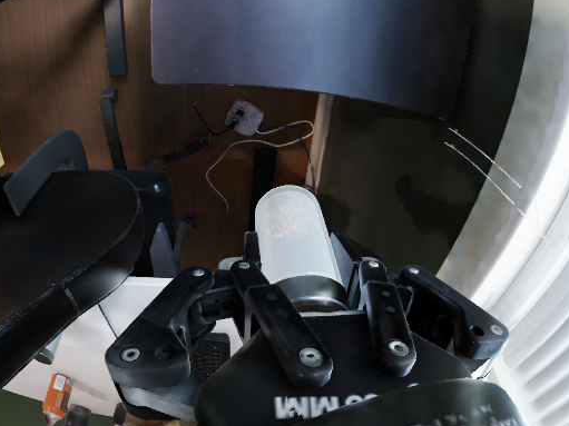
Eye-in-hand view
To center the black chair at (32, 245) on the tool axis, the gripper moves 0.32m left and 0.07m down.
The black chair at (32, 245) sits 0.37m from the gripper's fingertips.
